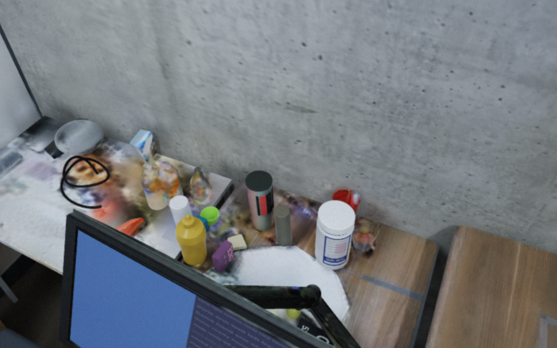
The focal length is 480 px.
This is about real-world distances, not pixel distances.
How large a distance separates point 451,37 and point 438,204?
54.6cm

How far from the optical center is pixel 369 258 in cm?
150.8

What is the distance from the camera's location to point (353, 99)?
131.7 centimetres

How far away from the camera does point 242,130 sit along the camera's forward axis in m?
1.607

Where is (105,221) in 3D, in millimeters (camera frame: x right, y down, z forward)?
(-607, 166, 1687)

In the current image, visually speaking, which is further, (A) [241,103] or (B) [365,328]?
(A) [241,103]

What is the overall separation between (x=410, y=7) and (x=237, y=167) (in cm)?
88.9

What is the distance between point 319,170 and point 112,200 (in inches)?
30.44

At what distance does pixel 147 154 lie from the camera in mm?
1824

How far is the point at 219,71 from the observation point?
4.837 feet

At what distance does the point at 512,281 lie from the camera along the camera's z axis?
1292mm

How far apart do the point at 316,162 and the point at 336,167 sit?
0.229 feet

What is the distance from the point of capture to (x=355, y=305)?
1.397 metres

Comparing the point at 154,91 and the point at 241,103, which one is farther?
the point at 154,91

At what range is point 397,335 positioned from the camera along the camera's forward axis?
1.330m

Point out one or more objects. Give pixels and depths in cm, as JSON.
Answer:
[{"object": "purple box", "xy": [220, 260], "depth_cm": 144.7}, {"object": "tall cylindrical container", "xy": [261, 206], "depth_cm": 149.7}, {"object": "mustard bottle", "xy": [188, 231], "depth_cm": 141.2}, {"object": "grey cylinder", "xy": [283, 220], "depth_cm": 144.9}, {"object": "white wipes canister", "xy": [340, 220], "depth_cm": 135.4}]

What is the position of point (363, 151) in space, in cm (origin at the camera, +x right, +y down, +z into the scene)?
(25.5, -6.8, 143.0)

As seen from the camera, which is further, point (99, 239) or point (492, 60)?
point (492, 60)
